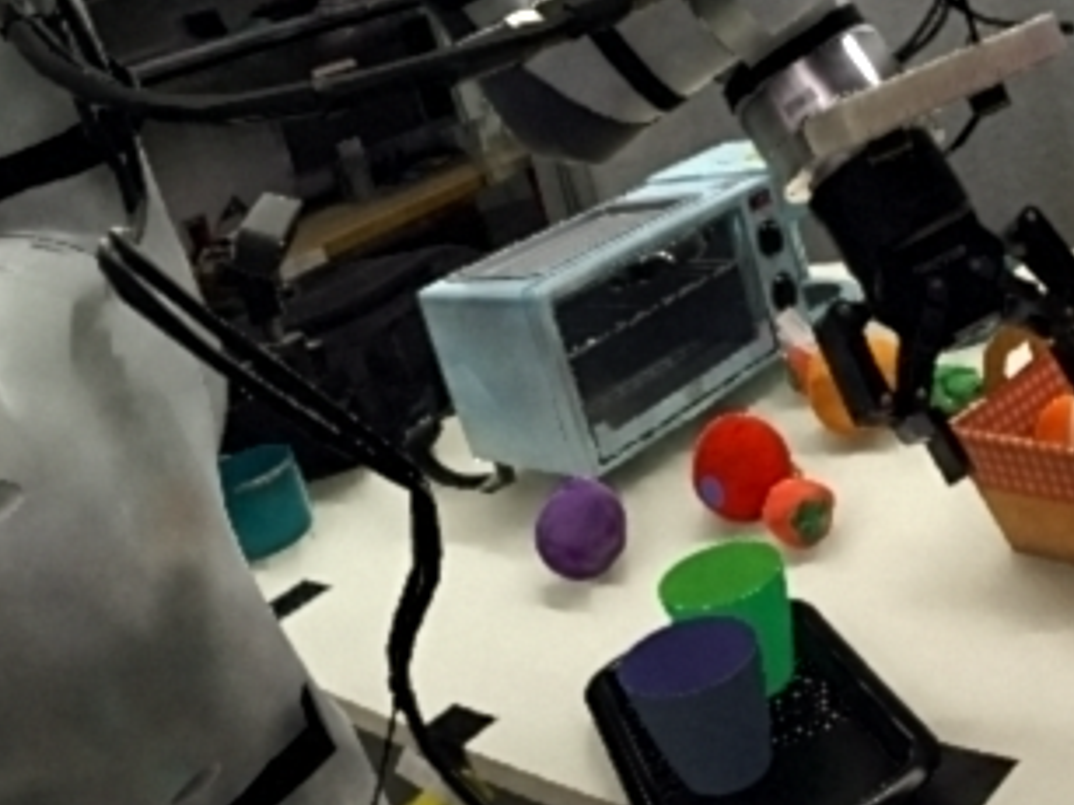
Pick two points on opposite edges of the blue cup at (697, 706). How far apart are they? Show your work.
True span: about 6.6 cm
Endpoints: (640, 716), (765, 695)
Span in pixels = sqrt((765 - 640)^2 + (716 - 695)^2) = 127 px
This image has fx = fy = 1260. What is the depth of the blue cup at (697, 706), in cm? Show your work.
Depth = focal length * true span / span in pixels = 1260 * 6.6 / 127 = 65.5 cm
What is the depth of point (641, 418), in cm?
110.3
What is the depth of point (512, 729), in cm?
76.7
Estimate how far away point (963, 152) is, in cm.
184.0
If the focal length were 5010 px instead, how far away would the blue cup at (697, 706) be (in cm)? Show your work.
Depth = focal length * true span / span in pixels = 5010 * 6.6 / 127 = 260.4 cm
